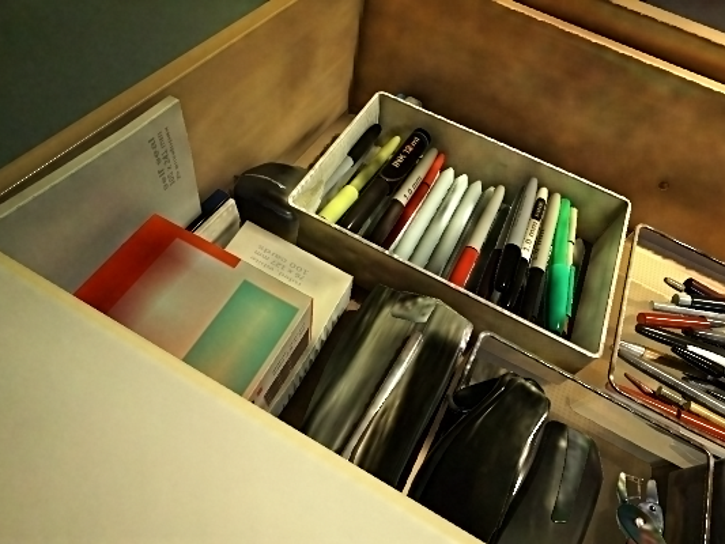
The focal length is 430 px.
Prompt: Along the viewing direction, how far away is the grey marker at 527,208? In mm, please.
Response: 328 millimeters

Prompt: Find the depth of the point at 222,108. In mm, please.
Response: 262 millimeters

Prompt: depth of the point at 543,448
In mm, please.
Response: 245 millimeters

Prompt: Depth estimate for the point at 178,0, please. In mm, please.
Response: 273 millimeters

Prompt: How far back from the lens is the point at 382,255? In mm, please.
Response: 281 millimeters

Prompt: Say whether the point at 321,6 sits closer to the lens than the point at 246,21 does.
Response: no

Prompt: How far away does the point at 618,113 sit from the point where this was shot? In mm, please.
Response: 328 millimeters

